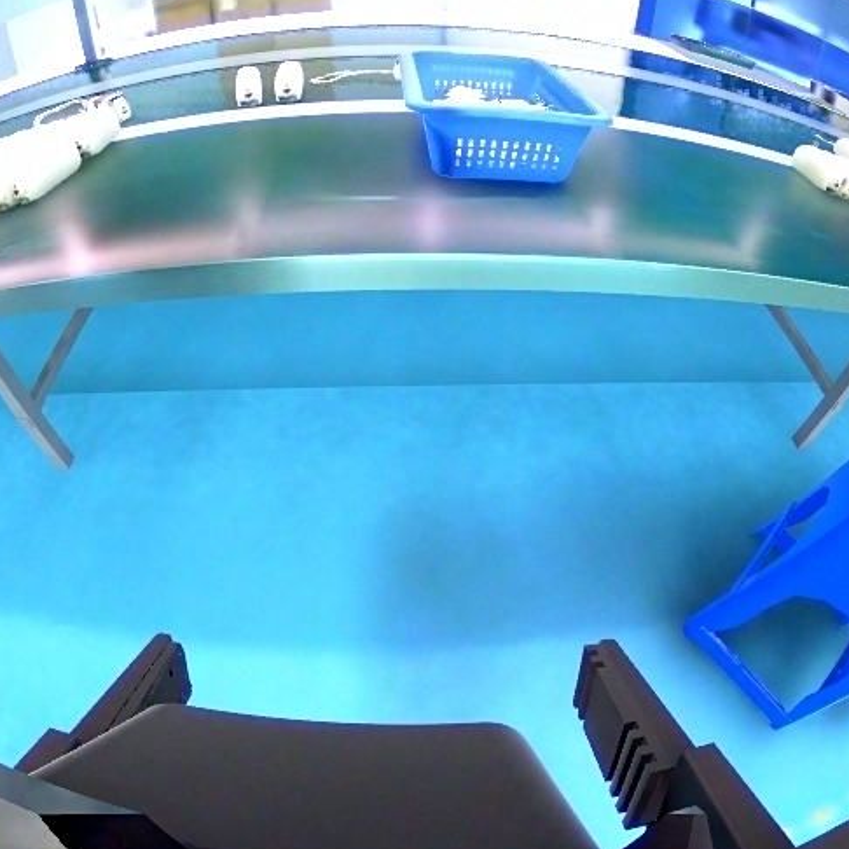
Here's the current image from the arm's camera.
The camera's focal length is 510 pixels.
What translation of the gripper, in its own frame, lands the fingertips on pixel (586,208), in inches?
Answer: 5.7 in to the right, 6.5 in up, 11.8 in forward
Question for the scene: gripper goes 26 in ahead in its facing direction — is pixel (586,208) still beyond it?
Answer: No
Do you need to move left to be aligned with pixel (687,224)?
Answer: No
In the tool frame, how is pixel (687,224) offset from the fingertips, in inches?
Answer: 9.3 in to the right, 6.3 in up, 11.6 in forward
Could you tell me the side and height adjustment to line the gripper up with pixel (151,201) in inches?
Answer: 8.2 in to the left, 7.1 in up
